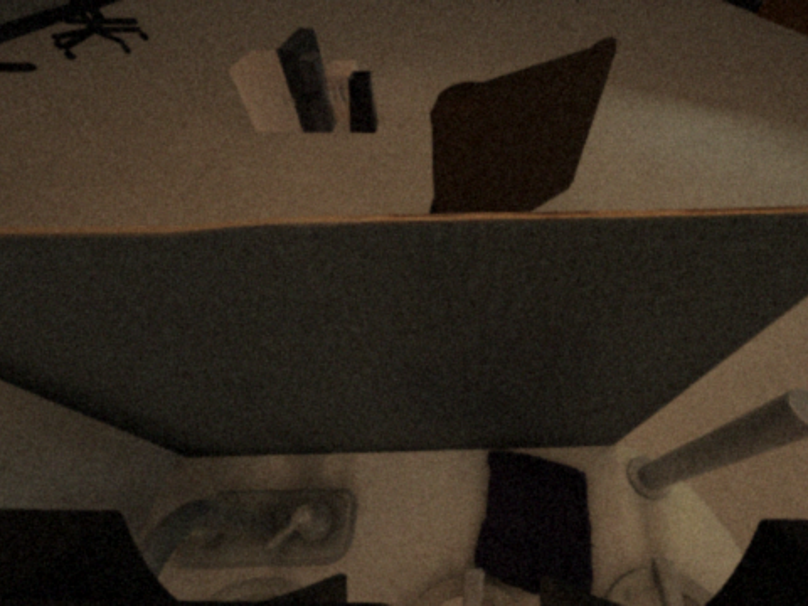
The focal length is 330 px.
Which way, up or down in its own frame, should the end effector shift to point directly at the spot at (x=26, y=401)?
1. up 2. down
1.

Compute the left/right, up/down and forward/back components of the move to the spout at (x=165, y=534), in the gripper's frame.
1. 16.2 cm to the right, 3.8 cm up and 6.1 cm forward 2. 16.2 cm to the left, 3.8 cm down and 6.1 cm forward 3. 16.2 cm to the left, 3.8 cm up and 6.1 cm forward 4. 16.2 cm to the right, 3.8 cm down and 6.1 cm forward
2.

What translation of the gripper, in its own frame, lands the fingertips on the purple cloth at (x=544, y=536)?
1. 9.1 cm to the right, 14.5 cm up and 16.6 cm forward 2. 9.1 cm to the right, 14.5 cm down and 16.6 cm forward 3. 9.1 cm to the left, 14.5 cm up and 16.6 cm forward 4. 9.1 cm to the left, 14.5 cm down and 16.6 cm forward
2.

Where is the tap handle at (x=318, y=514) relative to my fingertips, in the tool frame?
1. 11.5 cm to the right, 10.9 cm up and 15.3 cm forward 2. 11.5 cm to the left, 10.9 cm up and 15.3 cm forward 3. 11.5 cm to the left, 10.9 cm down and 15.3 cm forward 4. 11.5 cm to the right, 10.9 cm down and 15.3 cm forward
3.

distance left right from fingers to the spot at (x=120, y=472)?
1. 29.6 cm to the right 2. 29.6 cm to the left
2.

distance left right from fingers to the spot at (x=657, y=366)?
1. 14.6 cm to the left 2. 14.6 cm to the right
2.

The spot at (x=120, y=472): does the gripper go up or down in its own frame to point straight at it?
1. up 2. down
2.

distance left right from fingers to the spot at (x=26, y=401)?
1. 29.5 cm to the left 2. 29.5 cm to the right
1.

